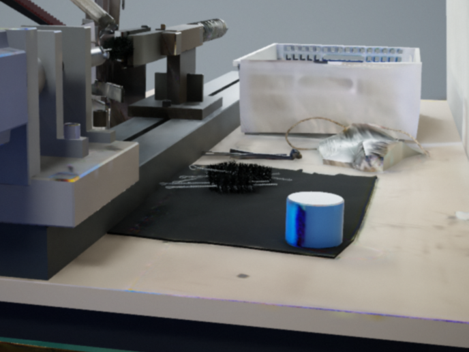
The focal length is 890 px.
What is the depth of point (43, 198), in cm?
64.8
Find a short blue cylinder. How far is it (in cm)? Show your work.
Position in the image: (322, 222)
Endpoints: (286, 219), (343, 221)
Size in pixels = sqrt((343 - 286)**2 + (221 - 219)**2) = 57 px
True size ~ 4.8 cm
Depth = focal length * true size / size in pixels = 890 * 4.8 / 57 = 74.9 cm
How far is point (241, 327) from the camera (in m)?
0.662
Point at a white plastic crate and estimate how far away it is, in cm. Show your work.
Position in the image: (265, 100)
Endpoints: (239, 89), (420, 92)
Size in pixels = sqrt((420 - 239)**2 + (92 - 89)**2) = 181 px
True size ~ 25.3 cm
Depth = focal length * true size / size in pixels = 890 * 25.3 / 181 = 124.4 cm
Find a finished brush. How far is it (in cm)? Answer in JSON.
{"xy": [238, 187], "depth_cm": 93.8}
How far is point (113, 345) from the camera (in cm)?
68.8
